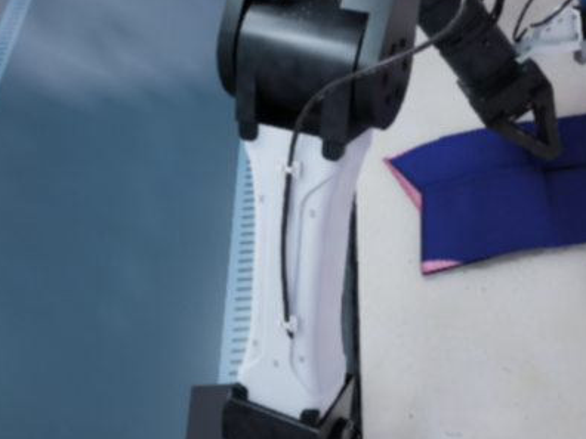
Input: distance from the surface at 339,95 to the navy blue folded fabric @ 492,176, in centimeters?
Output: 36.1 cm.
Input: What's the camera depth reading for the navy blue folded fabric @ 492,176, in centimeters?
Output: 64.6 cm.
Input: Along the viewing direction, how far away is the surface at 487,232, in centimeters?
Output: 63.9 cm.
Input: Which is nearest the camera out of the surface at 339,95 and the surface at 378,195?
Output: The surface at 339,95.
